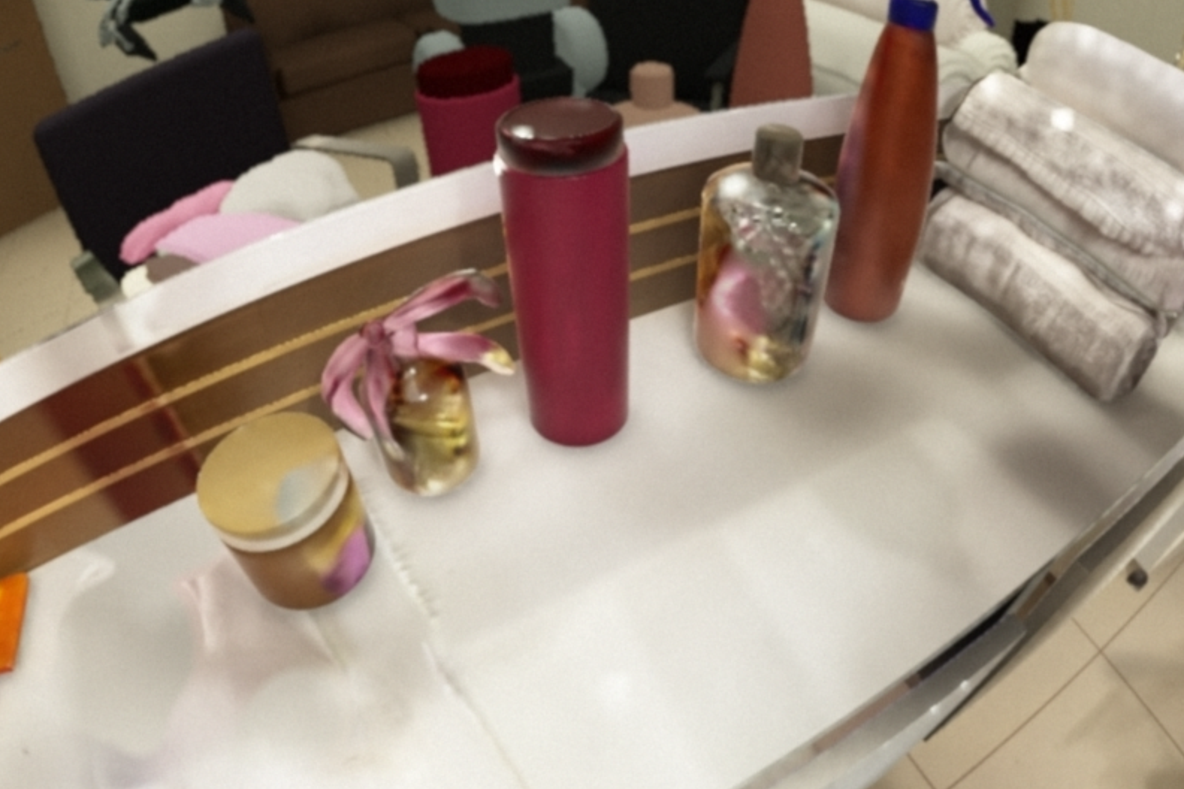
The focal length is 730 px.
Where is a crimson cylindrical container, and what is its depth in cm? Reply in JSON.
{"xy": [544, 248], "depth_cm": 32.1}
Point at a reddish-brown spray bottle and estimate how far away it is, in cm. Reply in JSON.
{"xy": [864, 286], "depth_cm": 46.3}
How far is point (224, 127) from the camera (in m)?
0.285
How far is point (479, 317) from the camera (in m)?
0.440
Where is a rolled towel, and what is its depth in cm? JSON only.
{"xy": [1154, 232], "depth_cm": 36.2}
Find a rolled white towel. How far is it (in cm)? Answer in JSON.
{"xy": [1127, 99], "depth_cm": 36.4}
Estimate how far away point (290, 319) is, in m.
0.375
